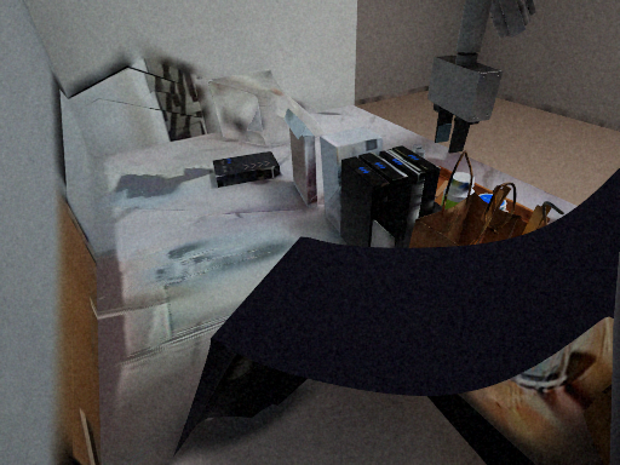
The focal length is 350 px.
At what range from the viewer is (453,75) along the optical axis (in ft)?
2.123

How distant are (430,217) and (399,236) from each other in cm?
13.4

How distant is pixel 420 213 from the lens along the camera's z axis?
1.952 feet

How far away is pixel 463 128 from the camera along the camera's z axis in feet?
2.237

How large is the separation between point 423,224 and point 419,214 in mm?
151

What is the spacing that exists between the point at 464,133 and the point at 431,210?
206 mm

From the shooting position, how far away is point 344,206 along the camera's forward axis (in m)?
0.631

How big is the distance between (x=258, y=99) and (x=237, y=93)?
0.073 meters

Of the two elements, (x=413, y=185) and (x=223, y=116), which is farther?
(x=223, y=116)

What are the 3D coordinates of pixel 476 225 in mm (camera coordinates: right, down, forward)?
(243, -10, 510)

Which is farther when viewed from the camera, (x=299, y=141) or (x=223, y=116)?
(x=223, y=116)

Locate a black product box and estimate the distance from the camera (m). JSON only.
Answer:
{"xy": [369, 200], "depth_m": 0.533}

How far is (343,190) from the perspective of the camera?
61.7 centimetres

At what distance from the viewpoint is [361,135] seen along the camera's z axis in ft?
2.083

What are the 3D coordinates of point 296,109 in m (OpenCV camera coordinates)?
(-0.041, -0.363, 1.030)

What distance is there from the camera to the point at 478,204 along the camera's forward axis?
0.503 metres

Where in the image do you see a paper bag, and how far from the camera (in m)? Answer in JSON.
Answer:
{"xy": [448, 223], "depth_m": 0.491}

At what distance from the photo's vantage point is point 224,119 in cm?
110.2

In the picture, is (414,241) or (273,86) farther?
(273,86)
